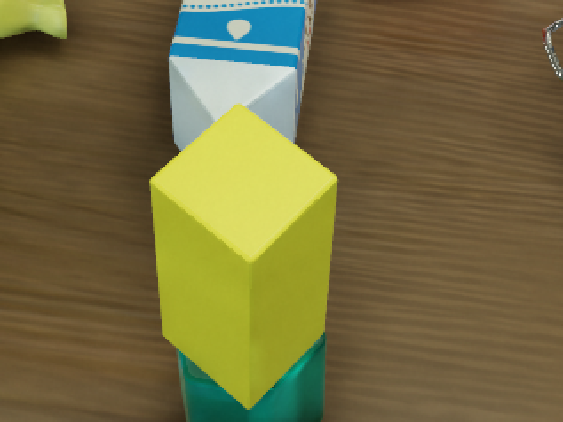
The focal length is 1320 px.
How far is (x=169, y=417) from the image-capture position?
0.361 meters

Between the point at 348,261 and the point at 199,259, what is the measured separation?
116mm

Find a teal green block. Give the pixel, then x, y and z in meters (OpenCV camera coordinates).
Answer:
(302, 390), at (0.005, 0.046, 0.337)

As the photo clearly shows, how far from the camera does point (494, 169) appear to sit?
0.421 meters

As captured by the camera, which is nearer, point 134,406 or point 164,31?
point 134,406

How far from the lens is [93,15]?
1.522 feet

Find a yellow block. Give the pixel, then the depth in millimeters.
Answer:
(229, 226), 276 millimeters

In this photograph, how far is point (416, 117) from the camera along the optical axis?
435 mm

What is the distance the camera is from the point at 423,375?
1.219 feet

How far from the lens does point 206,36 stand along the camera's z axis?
0.400 m

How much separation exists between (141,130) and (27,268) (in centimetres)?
6.4

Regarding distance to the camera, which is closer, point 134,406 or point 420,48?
point 134,406

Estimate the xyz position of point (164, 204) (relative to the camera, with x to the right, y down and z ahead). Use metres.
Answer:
(-0.025, -0.001, 0.284)

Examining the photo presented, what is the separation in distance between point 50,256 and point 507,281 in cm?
13.7

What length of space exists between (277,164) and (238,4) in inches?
5.33

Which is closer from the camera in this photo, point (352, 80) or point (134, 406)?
point (134, 406)

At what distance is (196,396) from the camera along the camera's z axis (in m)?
0.328

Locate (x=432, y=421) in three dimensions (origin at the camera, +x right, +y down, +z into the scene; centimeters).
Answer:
(4.2, 5.8, 36.2)

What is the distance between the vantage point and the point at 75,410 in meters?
0.362
